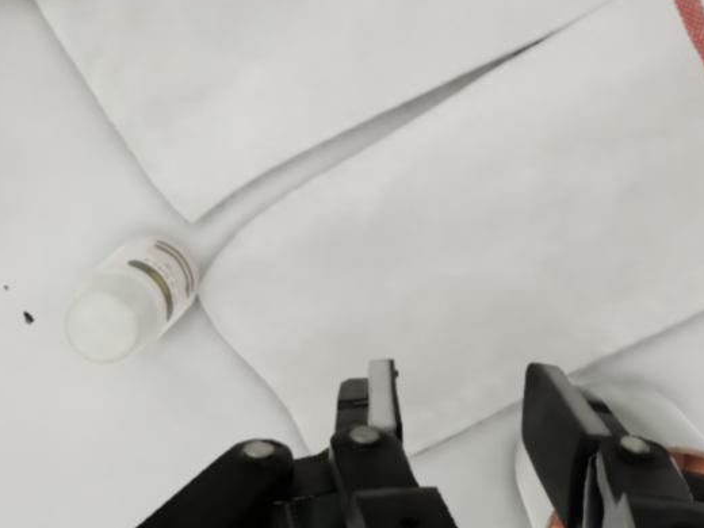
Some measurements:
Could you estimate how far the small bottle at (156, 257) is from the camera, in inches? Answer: 11
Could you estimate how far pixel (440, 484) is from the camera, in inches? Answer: 14
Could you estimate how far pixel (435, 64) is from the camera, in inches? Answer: 11
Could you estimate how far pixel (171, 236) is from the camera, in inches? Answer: 12
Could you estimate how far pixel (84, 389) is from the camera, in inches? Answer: 13
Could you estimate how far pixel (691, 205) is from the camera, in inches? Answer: 12
